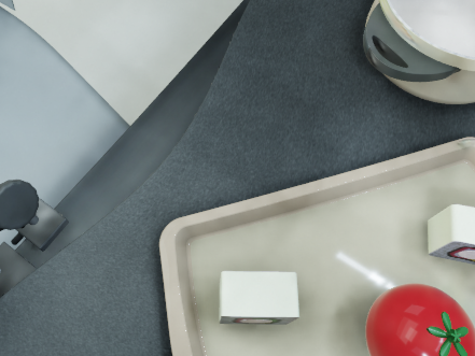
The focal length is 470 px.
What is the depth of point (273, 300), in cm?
22.5
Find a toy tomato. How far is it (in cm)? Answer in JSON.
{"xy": [429, 326], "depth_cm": 21.1}
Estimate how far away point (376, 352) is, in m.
0.221
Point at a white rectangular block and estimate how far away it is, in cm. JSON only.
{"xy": [255, 298], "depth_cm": 22.6}
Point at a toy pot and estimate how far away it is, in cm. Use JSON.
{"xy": [450, 31], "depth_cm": 35.1}
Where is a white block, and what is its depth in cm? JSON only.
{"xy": [445, 239], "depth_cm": 24.9}
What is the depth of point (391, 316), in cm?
22.0
